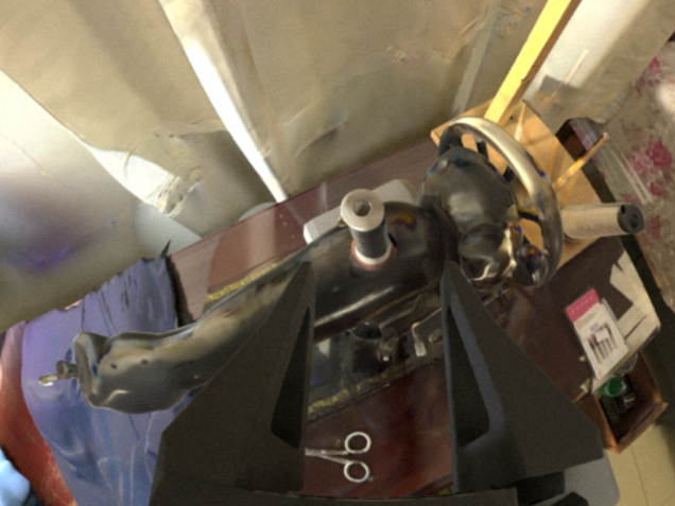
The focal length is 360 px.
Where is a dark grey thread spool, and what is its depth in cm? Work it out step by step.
Pixel: (365, 220)
Opposite edges: (351, 232), (386, 219)
Span in pixels = sqrt((386 - 351)^2 + (232 - 219)^2) = 37 px
True span ≈ 1.6 cm
Distance = focal length * true span / span in pixels = 360 * 1.6 / 37 = 15.6 cm
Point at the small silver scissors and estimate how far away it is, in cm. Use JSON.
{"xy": [328, 454], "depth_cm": 31.4}
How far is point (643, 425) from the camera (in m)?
0.352
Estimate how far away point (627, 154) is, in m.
0.771
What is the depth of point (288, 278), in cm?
20.9
